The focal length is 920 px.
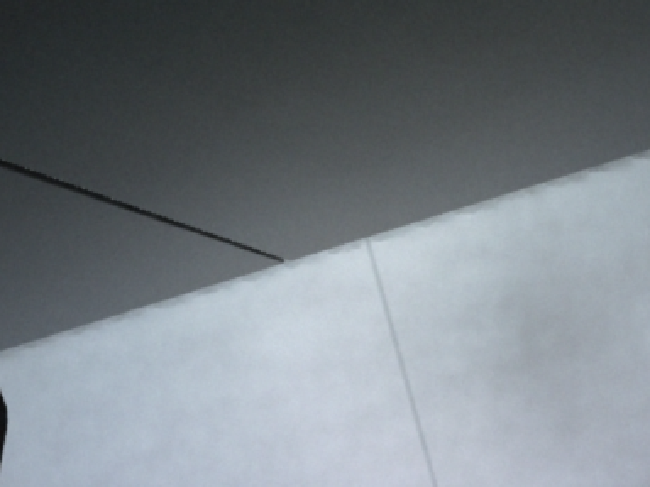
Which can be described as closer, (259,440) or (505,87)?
(505,87)

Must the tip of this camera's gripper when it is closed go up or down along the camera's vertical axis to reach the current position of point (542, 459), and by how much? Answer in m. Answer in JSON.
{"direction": "down", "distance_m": 0.179}

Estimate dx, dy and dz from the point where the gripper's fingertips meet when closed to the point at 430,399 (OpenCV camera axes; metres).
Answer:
(0.091, 0.131, 0.748)

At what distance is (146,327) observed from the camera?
935mm

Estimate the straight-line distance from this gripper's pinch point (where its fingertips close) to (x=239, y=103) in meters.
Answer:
0.31

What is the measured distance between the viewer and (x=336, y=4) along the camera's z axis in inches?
13.17

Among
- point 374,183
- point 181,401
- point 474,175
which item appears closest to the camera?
point 374,183

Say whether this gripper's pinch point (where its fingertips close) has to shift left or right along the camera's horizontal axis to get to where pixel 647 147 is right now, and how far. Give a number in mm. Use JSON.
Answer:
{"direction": "right", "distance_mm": 250}

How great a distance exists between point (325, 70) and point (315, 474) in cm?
56.1

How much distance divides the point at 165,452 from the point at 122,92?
0.62 m

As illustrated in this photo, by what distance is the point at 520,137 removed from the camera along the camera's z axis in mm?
592

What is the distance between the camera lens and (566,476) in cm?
81.3

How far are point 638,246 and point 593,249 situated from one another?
1.58 inches

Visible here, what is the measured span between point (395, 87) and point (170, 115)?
10.9cm

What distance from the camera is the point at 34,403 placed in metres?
0.96

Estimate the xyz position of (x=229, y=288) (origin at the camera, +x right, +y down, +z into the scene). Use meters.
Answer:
(-0.095, 0.045, 0.918)

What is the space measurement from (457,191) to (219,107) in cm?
33.4

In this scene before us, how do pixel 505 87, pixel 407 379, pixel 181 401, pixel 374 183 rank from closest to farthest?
pixel 505 87 < pixel 374 183 < pixel 407 379 < pixel 181 401

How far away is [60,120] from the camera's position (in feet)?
1.23

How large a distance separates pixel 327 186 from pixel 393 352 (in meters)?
0.32

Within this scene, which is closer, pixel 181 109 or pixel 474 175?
pixel 181 109

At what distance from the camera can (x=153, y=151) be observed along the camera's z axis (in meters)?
0.44

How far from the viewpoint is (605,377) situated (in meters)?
0.81

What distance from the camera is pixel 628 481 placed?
0.80 meters

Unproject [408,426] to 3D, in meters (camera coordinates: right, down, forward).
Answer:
(0.078, 0.171, 0.855)

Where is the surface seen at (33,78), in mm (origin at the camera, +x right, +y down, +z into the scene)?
(-104, -59, 331)
